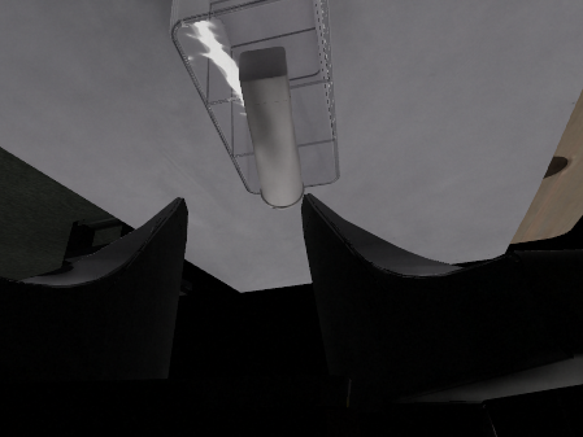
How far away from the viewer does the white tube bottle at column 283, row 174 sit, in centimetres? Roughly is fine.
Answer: 18 centimetres
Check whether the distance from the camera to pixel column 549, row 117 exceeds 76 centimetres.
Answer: no
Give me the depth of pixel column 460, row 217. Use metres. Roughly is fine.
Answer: 0.52 metres
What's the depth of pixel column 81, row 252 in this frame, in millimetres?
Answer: 529 millimetres
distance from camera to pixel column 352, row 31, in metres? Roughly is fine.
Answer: 0.25 metres
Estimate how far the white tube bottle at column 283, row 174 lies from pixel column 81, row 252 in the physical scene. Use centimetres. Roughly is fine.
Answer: 48 centimetres
